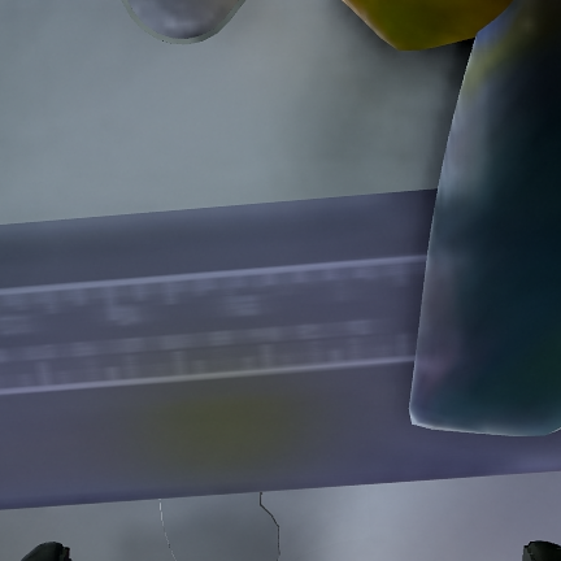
Operator: how far do the fingers have to go forward to get to point x=33, y=12
[centimetres]
Robot: 8.8 cm.
Operator: How far do I shift left or right to line up with point x=559, y=81 (centimetres)?
Robot: 4.9 cm to the right.
Operator: Should you shift left or right to be lined up with point x=33, y=12?
Robot: Left.
Operator: How much approach distance remains between the fingertips and point x=559, y=81 (centimetres)?
Robot: 7.4 cm.
